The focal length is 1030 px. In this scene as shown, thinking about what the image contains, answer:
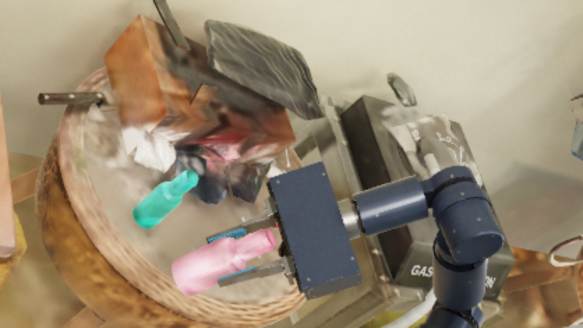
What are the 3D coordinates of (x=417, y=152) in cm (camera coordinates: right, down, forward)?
(24.5, -2.2, 199.0)

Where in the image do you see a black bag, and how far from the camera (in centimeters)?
(230,59), 160.5 centimeters

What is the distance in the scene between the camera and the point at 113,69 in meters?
1.710

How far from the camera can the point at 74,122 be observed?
5.310 feet

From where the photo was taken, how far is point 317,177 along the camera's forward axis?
130.6 cm

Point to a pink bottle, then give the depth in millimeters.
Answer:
(223, 250), 1273 millimeters

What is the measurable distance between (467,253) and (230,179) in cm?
60.0

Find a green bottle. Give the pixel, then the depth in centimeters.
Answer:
(166, 191), 154.2 centimeters

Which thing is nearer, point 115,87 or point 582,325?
point 582,325

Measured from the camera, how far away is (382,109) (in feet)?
6.617

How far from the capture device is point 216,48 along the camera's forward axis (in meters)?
1.608

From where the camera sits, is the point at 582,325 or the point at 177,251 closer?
the point at 582,325

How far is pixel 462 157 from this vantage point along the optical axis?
6.905 feet

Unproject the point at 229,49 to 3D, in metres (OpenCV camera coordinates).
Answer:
(-0.098, -0.181, 1.624)

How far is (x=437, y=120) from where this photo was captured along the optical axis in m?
2.120

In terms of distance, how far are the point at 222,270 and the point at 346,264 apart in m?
0.155

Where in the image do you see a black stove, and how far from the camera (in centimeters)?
(377, 157), 193.5 centimeters

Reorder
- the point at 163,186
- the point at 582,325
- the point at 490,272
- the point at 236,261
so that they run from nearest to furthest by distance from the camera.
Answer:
the point at 582,325
the point at 236,261
the point at 163,186
the point at 490,272

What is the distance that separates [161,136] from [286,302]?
0.346m

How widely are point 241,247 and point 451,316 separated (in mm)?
355

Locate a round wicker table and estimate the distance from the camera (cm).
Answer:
[110, 278], 158.4 cm

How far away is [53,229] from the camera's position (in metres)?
1.630
